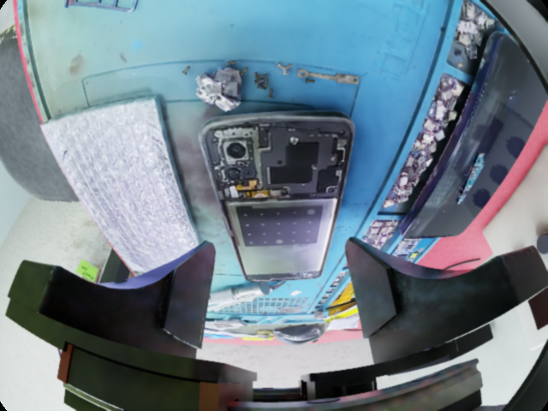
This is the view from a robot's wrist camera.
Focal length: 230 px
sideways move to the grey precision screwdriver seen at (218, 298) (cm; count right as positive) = -6.3
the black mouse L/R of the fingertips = right
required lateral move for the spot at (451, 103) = right
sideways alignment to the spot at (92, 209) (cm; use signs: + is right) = -13.8
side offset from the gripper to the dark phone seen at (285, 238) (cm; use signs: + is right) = +0.5
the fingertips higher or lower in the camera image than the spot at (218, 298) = higher
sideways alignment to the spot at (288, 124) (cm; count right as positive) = +0.4
